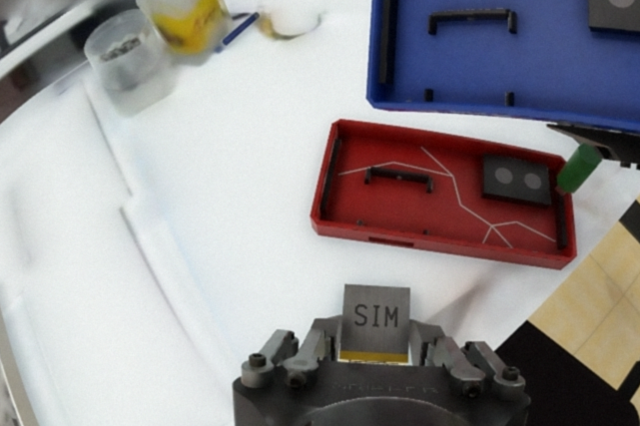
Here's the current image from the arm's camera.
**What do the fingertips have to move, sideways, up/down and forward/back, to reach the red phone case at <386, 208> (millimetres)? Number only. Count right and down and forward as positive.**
[8, -65, 39]

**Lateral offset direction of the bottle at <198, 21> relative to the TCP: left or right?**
left

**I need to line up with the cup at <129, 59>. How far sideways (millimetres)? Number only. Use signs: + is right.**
-211

